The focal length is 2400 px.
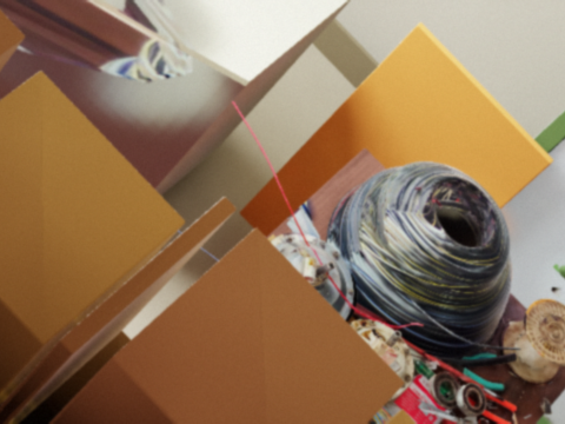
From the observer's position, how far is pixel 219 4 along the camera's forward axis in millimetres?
5048

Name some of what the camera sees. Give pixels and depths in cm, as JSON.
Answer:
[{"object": "beige spool", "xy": [559, 344], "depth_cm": 462.3}, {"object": "ball bearing", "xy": [477, 395], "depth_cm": 454.0}]

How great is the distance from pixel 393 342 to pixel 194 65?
2.838ft

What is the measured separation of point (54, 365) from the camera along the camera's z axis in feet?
8.104

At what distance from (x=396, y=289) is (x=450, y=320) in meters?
0.126

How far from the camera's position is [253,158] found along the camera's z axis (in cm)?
568.3

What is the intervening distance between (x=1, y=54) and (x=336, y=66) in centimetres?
336.3

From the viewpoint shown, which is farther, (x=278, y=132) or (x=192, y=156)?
(x=278, y=132)

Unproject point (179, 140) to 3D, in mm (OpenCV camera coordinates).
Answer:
(-218, -151, 5081)

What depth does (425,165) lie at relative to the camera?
14.906 ft

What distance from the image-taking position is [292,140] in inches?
227.23

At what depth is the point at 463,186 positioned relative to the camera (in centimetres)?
452.2

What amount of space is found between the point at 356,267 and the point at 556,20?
1250 mm

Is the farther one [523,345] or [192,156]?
[192,156]

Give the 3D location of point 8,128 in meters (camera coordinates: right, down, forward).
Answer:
(-0.298, -0.090, 2.616)

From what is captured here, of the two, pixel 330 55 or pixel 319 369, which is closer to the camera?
pixel 319 369

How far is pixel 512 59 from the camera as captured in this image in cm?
564.8

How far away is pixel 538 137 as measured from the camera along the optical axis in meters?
4.990
